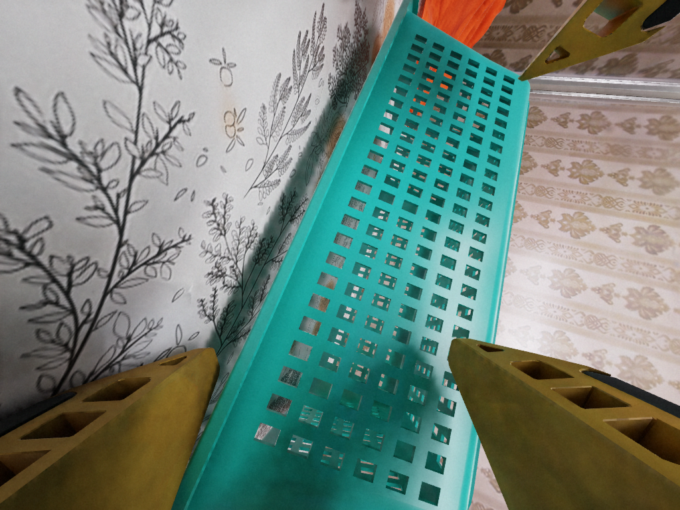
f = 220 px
what is distance of the teal plastic basket at 301,483 to the camera
Options: 8.3cm | 12.6cm | 5.4cm
Answer: 8.3cm
Range to the spot at 181,11?
Options: 9.4cm | 14.4cm | 4.0cm | 6.2cm
Answer: 6.2cm
I want to know how far the spot at 227,340 is from the camera.
Options: 2.5cm | 5.5cm | 1.2cm | 11.9cm
Answer: 11.9cm
The spot at 540,324 — depth?
Options: 97.9cm | 48.6cm
Answer: 48.6cm
